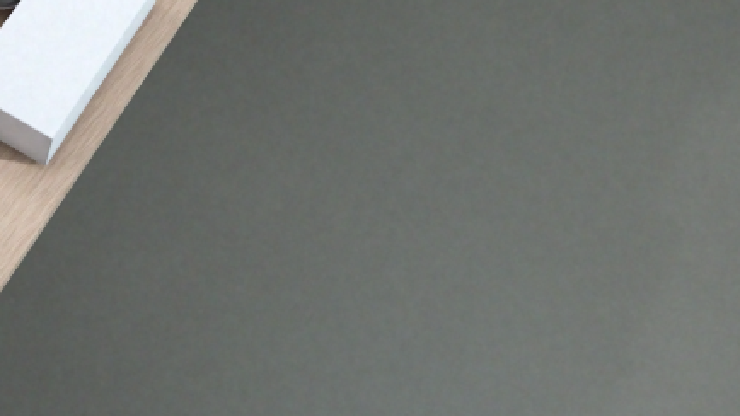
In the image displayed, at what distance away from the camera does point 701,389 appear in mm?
2413

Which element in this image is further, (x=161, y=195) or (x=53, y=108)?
(x=161, y=195)

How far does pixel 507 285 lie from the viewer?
2.375m

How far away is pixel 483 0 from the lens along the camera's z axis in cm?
256.4

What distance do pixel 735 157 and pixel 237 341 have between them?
3.269ft

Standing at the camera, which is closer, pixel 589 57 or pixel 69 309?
pixel 69 309

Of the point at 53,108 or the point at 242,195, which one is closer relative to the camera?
the point at 53,108

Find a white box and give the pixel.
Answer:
[70,12]

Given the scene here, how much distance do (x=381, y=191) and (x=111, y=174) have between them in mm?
437

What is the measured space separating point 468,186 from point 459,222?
6.8 cm

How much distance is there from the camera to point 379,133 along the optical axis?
240.6cm

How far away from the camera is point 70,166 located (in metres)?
1.441

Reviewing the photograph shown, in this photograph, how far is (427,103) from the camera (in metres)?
2.454

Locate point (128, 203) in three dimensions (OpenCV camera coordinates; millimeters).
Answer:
(-372, -7, 2234)

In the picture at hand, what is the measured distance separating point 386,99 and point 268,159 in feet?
0.790

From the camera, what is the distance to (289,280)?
2266mm

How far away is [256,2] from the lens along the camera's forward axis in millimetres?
2426

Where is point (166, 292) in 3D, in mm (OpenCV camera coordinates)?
(-309, 128, 2201)
